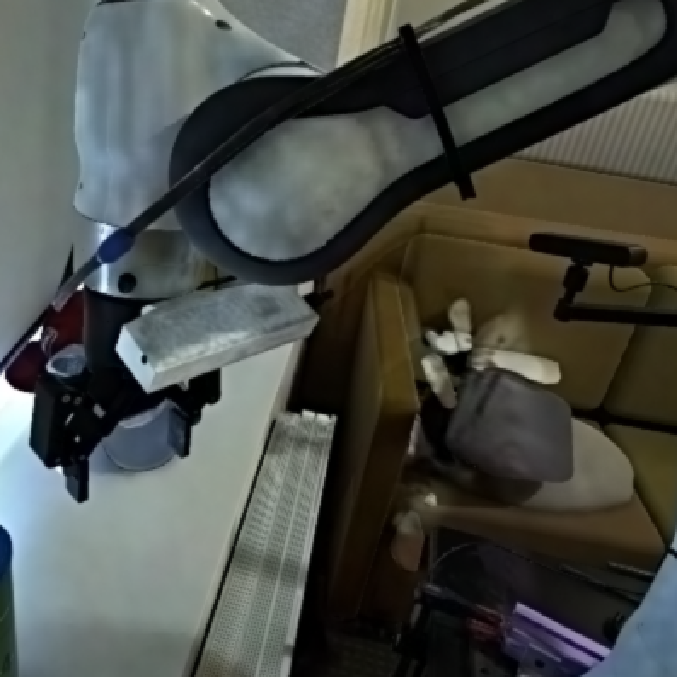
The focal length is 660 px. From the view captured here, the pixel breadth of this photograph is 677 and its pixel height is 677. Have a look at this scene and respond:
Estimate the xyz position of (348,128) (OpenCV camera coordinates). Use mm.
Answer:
(3, -90, 281)

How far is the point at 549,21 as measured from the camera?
0.279 meters

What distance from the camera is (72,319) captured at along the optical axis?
3.439 feet

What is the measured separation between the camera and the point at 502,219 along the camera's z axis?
6.299 ft

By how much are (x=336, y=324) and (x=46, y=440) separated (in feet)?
5.176

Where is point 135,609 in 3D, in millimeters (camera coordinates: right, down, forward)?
(-227, 298, 732)

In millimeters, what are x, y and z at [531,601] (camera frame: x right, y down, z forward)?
(237, 331, 926)

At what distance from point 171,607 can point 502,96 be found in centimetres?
66.1

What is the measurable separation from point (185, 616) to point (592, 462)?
121.0cm

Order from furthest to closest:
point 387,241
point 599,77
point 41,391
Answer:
point 387,241
point 41,391
point 599,77

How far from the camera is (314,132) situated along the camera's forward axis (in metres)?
0.278

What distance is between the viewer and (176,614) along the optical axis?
74.0cm

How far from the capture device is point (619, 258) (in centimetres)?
95.2

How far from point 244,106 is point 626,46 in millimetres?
161

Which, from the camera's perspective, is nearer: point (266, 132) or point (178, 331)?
point (266, 132)

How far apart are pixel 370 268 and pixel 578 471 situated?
71.3cm

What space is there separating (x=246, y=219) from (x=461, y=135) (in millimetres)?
100

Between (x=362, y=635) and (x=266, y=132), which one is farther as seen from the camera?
(x=362, y=635)

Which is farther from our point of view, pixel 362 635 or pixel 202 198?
pixel 362 635

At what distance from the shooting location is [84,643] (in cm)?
68.5

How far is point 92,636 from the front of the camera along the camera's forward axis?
2.275ft

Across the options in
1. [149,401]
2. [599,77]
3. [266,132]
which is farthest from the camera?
[149,401]

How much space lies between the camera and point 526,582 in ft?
3.123
